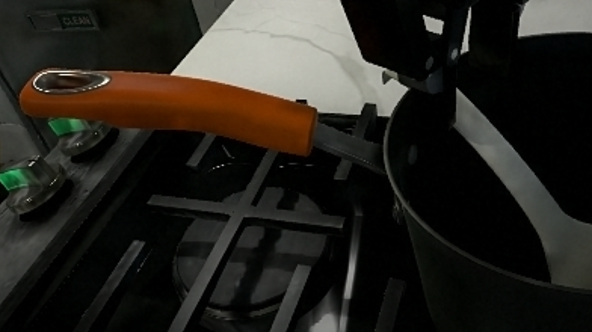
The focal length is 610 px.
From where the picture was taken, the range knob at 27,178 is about 51.2 cm away.
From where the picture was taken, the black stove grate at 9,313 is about 40.1 cm away.
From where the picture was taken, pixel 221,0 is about 113.5 cm away.
